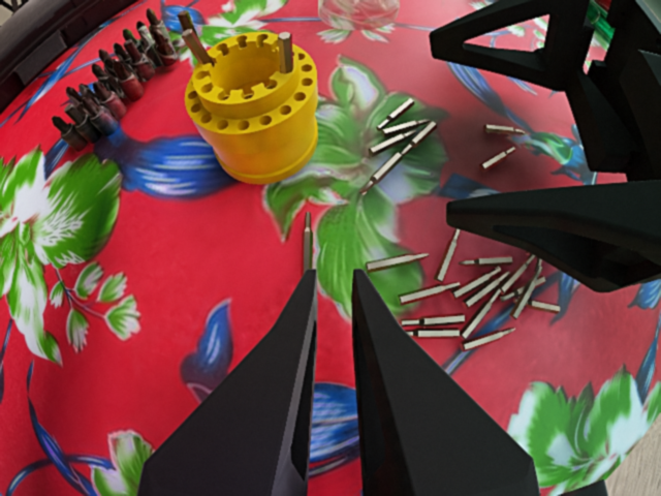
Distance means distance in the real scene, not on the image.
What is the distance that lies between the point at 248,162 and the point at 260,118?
0.024 meters

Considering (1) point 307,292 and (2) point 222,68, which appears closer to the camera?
(1) point 307,292

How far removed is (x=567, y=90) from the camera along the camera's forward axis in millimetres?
120

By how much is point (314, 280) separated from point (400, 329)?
0.104 ft

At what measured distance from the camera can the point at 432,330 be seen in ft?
0.387

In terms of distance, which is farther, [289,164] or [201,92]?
[289,164]

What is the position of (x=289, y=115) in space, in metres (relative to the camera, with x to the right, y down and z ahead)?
(-0.014, -0.044, 0.098)

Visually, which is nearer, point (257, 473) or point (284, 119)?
point (257, 473)

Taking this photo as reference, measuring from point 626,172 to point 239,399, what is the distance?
0.176m

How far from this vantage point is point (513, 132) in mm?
144

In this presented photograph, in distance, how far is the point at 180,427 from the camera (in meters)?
0.039

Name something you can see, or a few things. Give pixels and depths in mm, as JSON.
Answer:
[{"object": "yellow tiered screwdriver bit holder", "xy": [263, 104], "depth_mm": 94}, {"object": "small metal rod", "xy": [309, 256], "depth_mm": 125}]

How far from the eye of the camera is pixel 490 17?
3.69 inches

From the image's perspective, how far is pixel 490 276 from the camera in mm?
124

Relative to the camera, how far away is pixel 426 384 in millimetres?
50

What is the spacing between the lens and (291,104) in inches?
3.92

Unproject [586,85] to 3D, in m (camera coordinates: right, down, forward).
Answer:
(0.121, -0.077, 0.102)

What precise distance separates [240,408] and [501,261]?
121mm
